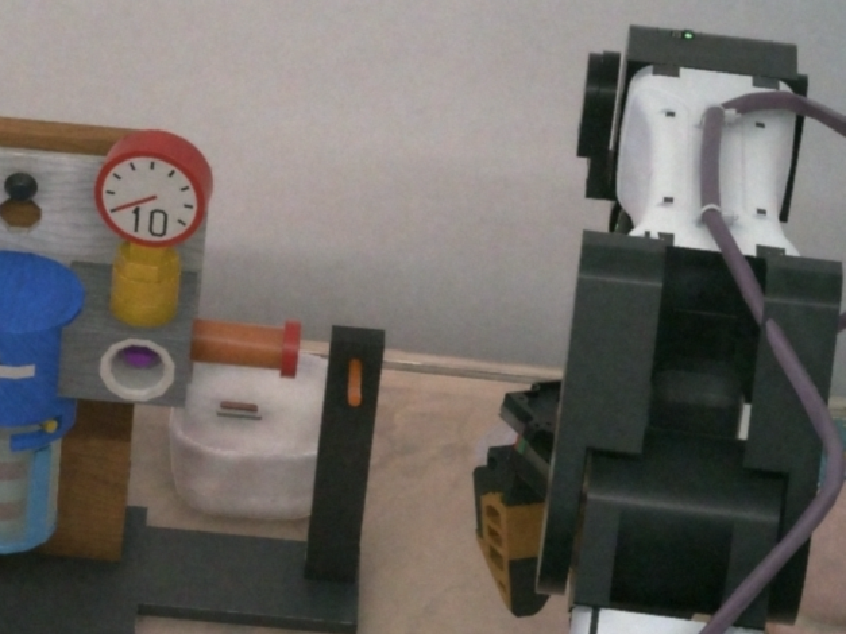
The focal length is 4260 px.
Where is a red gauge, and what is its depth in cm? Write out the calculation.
Position in the image: (134, 200)
Endpoints: (96, 180), (198, 227)
Size in pixels = √((198 - 96)² + (227 - 180)²) = 112 px
True size ≈ 4.8 cm
Depth = focal length × true size / size in pixels = 4260 × 4.8 / 112 = 182.6 cm
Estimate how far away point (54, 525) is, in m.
1.909
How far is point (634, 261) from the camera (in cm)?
144.6
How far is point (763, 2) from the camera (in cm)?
207.5
